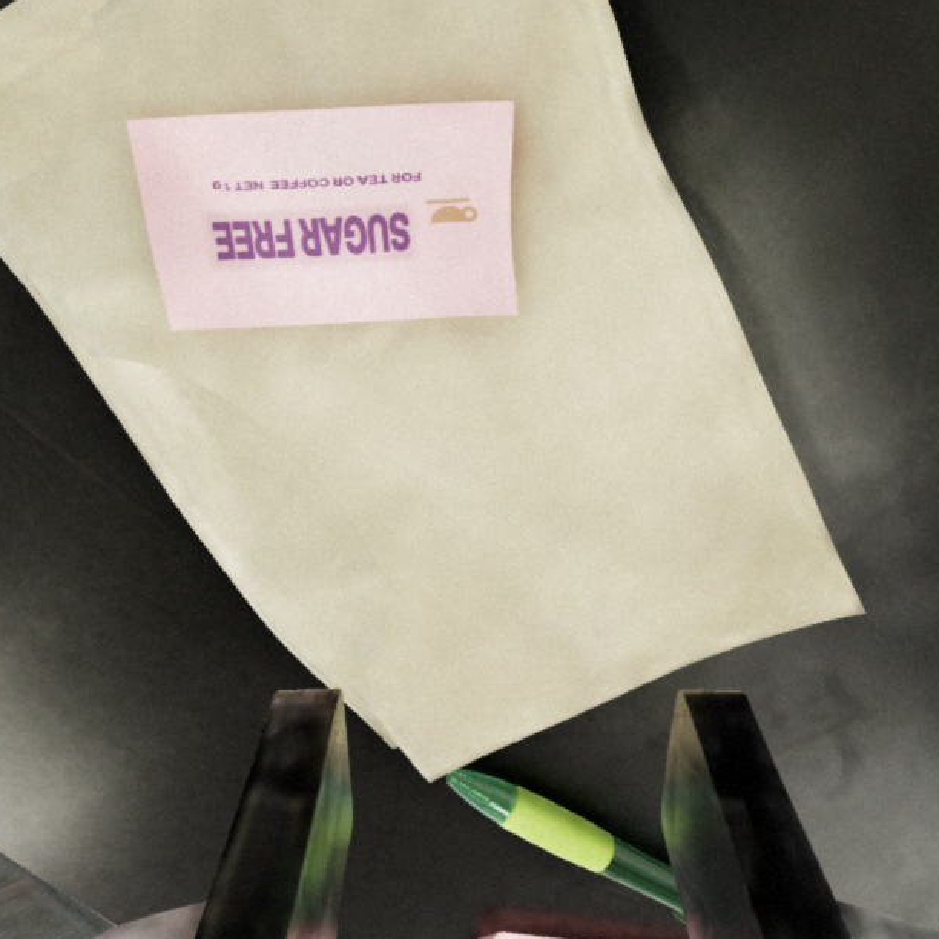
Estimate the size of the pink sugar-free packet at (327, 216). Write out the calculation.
True size ≈ 6.1 cm
Edge pixels: (147, 225), (510, 207)
Size in the image = sqrt((510 - 147)^2 + (225 - 207)^2) = 363 px
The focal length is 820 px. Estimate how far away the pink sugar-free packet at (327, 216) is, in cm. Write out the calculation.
Distance from the camera = focal length * true size / size in the image = 820 * 6.1 / 363 = 13.8 cm
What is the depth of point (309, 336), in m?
0.149
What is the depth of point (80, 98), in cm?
13.1
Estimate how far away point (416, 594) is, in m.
0.175
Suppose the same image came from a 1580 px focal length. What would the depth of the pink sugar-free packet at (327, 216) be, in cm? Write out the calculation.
Distance from the camera = focal length * true size / size in the image = 1580 * 6.1 / 363 = 26.6 cm
